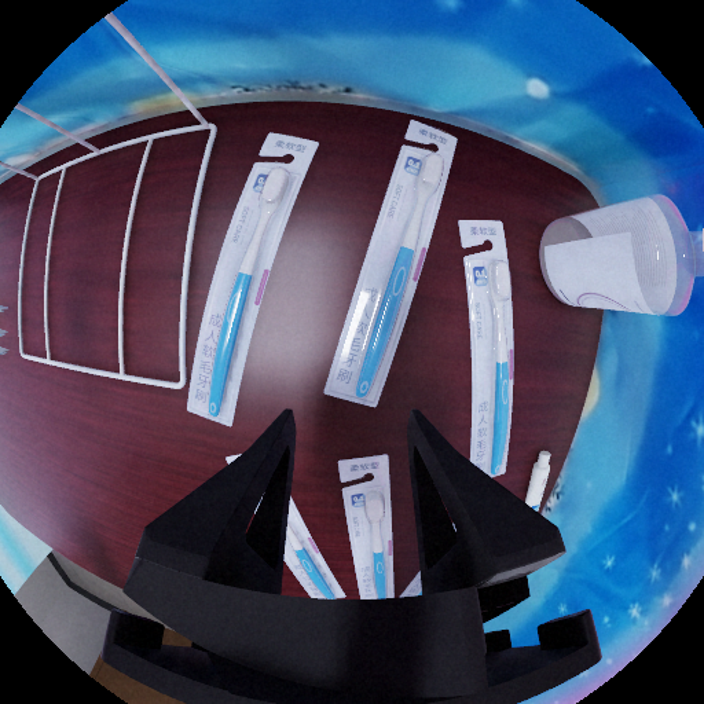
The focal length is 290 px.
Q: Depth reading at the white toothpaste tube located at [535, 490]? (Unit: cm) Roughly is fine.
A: 23 centimetres.
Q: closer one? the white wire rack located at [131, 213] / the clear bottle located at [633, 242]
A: The clear bottle.
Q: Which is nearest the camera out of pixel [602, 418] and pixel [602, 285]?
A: Pixel [602, 285].
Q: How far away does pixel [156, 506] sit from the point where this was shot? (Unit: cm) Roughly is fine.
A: 22 centimetres.
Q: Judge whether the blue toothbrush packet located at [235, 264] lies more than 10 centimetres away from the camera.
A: Yes.
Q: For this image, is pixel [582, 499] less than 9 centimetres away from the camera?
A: No.
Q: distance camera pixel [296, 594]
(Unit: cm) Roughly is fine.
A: 25 centimetres.
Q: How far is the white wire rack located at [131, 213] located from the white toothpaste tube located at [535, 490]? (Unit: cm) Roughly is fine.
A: 45 centimetres.
